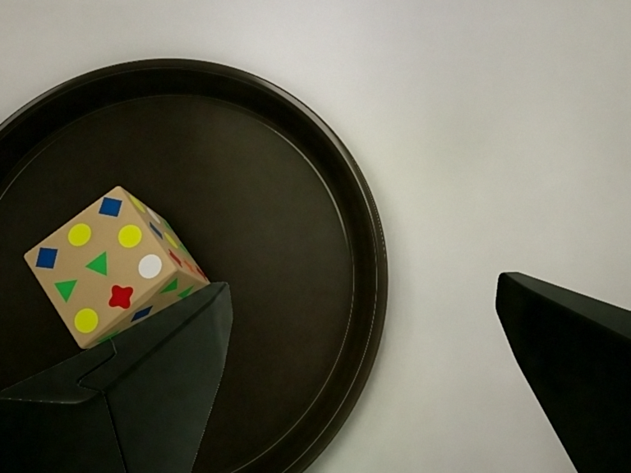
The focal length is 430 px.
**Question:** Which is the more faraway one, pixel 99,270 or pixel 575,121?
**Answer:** pixel 575,121

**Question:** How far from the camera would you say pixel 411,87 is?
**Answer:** 11.1 inches

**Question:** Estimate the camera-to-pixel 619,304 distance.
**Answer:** 9.8 inches

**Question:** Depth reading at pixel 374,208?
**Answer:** 9.7 inches

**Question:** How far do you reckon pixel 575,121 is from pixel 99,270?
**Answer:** 11.3 inches

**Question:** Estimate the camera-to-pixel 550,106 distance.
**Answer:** 10.8 inches

